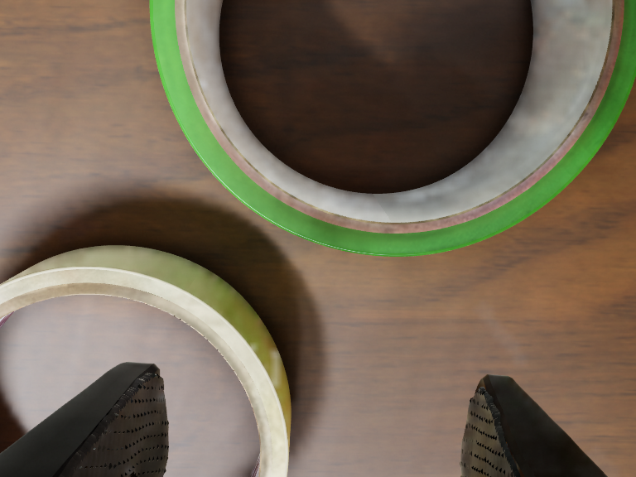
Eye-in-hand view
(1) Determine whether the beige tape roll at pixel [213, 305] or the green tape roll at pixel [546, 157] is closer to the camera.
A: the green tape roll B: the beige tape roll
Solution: A
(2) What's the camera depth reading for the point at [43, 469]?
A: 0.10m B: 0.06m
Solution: B
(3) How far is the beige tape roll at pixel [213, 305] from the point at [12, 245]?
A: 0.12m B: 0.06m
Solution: B
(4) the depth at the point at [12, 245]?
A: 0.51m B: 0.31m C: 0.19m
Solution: C
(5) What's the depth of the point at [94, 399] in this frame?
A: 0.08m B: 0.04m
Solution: A
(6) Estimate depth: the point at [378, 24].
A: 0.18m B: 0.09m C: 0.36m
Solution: A
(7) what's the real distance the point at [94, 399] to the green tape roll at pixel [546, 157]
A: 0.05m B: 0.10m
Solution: B
